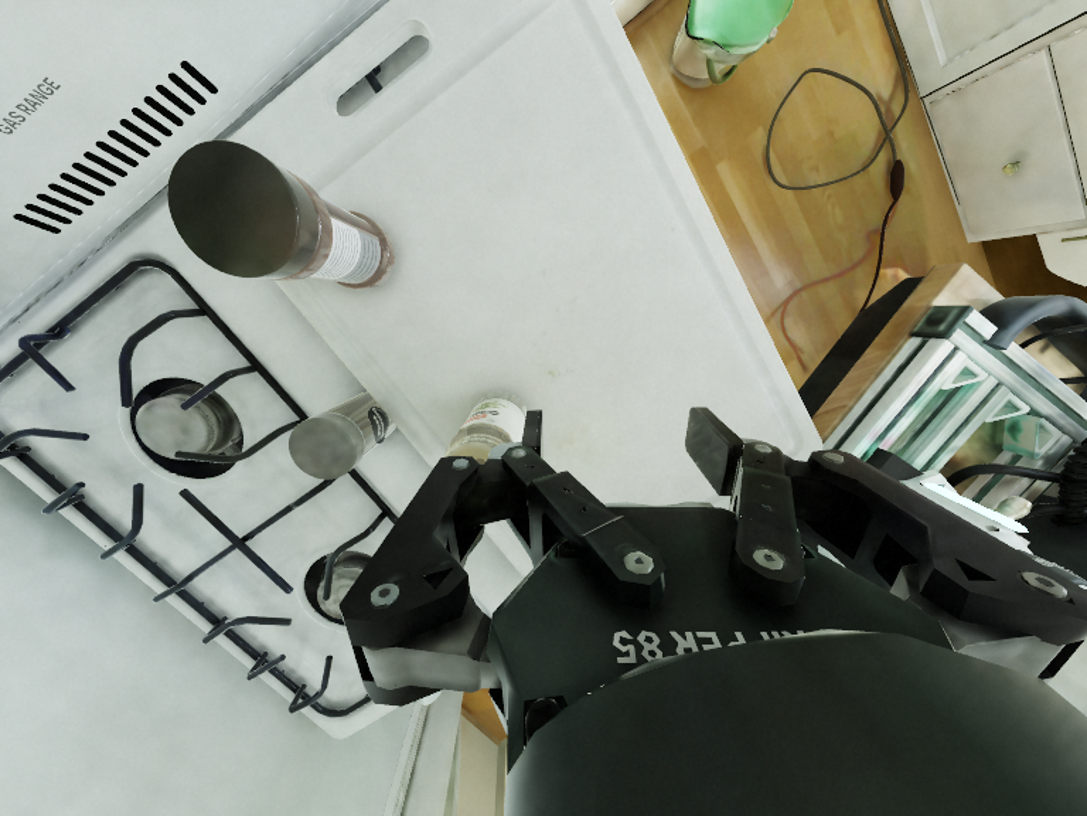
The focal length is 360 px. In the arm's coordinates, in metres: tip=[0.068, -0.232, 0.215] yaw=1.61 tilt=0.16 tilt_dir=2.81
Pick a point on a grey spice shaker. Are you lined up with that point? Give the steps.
Grey spice shaker: pixel (350, 408)
Where the gripper would land: (576, 376)
Error right in the image ≈ -0.170 m
Error up in the image ≈ -0.015 m
Image right, in the arm's axes = (cos(yaw), sin(yaw)) = (cos(1.61), sin(1.61)) = (-0.039, 0.999)
Image up, in the arm's axes = (-sin(yaw), cos(yaw)) = (-0.999, -0.039)
Move = error right × image right + error up × image up = -0.170 × (-0.039, 0.999) + (-0.015) × (-0.999, -0.039) = (0.022, -0.169) m
Goal = tip + move = (0.068, -0.232) + (0.022, -0.169) = (0.090, -0.401) m
Distance to move = √(0.022² + (-0.169)²) = 0.170 m
Lined up (within 0.02 m)? 0.170 ≥ 0.02, so no
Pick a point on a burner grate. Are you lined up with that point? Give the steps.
Burner grate: pixel (193, 500)
Where the gripper would land: (576, 376)
Error right in the image ≈ -0.332 m
Error up in the image ≈ -0.101 m
Image right, in the arm's axes = (cos(yaw), sin(yaw)) = (cos(1.61), sin(1.61)) = (-0.039, 0.999)
Image up, in the arm's axes = (-sin(yaw), cos(yaw)) = (-0.999, -0.039)
Move = error right × image right + error up × image up = -0.332 × (-0.039, 0.999) + (-0.101) × (-0.999, -0.039) = (0.114, -0.328) m
Goal = tip + move = (0.068, -0.232) + (0.114, -0.328) = (0.182, -0.560) m
Distance to move = √(0.114² + (-0.328)²) = 0.347 m
Lined up (within 0.02 m)? 0.347 ≥ 0.02, so no
